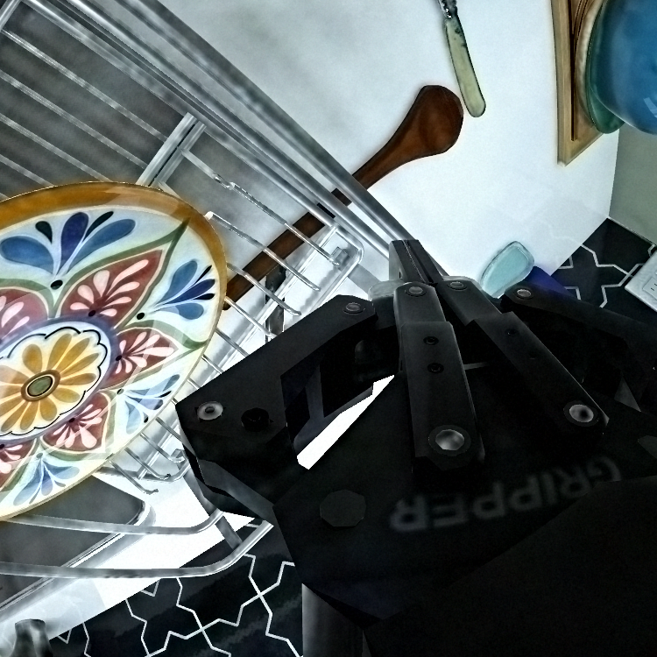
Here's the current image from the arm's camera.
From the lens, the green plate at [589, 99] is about sixteen inches away.
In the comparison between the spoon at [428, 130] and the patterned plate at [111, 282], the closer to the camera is the patterned plate.
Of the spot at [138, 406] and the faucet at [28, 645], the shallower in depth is the spot at [138, 406].
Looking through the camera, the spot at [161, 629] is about twenty-two inches away.
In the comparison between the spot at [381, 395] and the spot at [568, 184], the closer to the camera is the spot at [381, 395].
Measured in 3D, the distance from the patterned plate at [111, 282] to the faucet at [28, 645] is twenty-six inches.
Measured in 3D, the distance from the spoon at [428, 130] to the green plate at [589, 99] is nine inches.
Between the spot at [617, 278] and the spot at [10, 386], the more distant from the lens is the spot at [617, 278].
